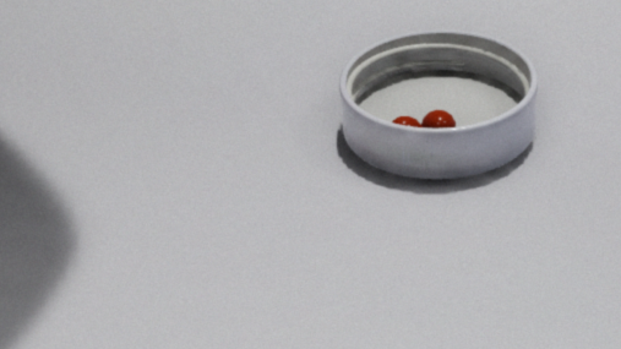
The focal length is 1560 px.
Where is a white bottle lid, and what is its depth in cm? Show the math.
Location: (497, 119)
Edge pixels: (342, 104), (536, 104)
Size in the image = 536 - 342 = 194 px
Real size ≈ 3.8 cm
Depth = focal length · real size / size in the image = 1560 · 3.8 / 194 = 30.6 cm
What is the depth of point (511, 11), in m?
0.360
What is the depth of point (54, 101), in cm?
33.1
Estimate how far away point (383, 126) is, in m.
0.299
